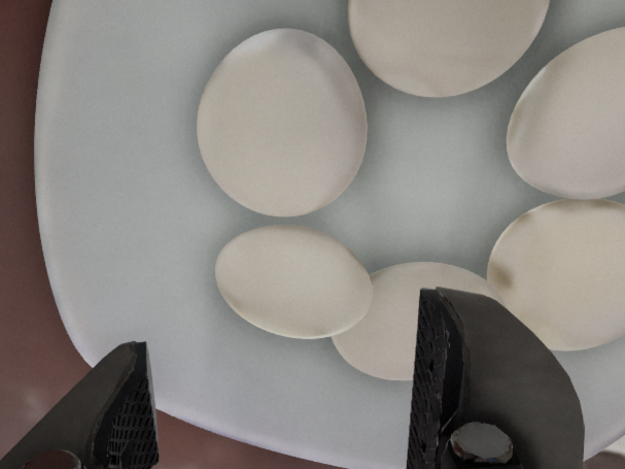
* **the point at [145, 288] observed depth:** 174 mm.
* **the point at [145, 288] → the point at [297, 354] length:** 48 mm.
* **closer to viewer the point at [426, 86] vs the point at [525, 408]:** The point at [525, 408].
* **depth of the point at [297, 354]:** 190 mm.
